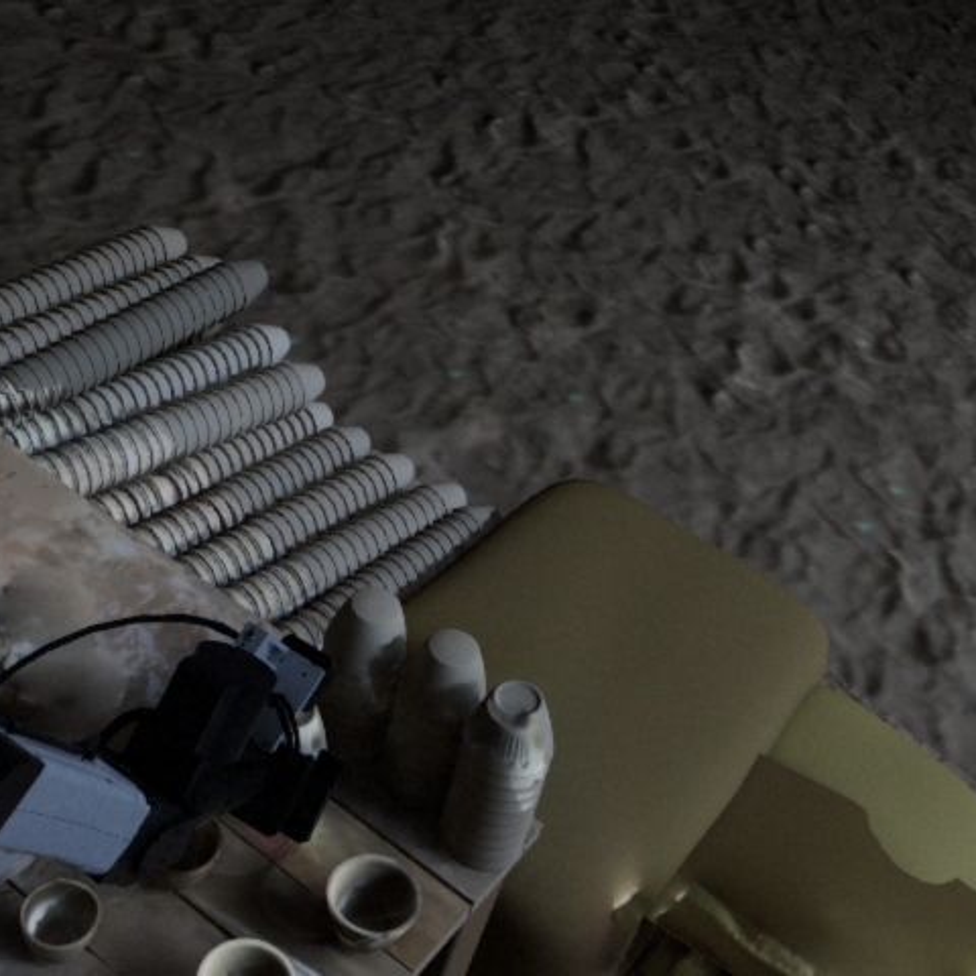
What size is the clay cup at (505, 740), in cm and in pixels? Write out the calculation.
Actual size ~ 6.8 cm
Opposite edges: (480, 767), (544, 702)
Size in pixels = sqrt((544 - 480)**2 + (767 - 702)**2) = 91 px
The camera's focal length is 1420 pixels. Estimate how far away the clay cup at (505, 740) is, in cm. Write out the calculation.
Distance = focal length * actual size / size in pixels = 1420 * 6.8 / 91 = 106.1 cm
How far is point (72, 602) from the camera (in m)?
1.23
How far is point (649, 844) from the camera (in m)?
1.46
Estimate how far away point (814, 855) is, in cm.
151.9
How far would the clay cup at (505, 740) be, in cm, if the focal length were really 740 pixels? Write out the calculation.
Distance = focal length * actual size / size in pixels = 740 * 6.8 / 91 = 55.3 cm
